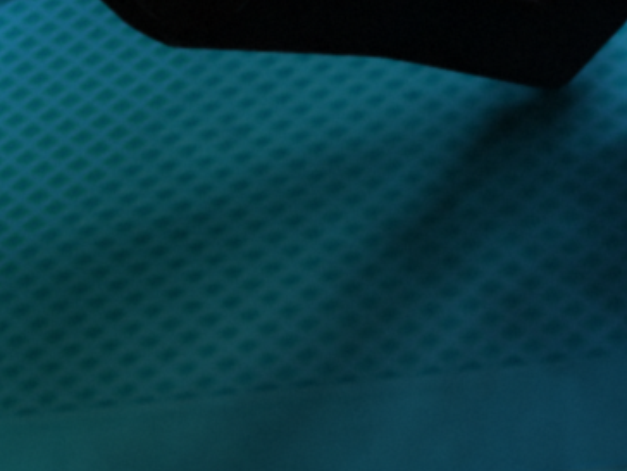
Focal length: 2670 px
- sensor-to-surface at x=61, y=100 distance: 31.8 cm
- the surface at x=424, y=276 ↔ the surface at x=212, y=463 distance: 3.1 cm
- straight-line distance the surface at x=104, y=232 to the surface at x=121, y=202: 0.5 cm
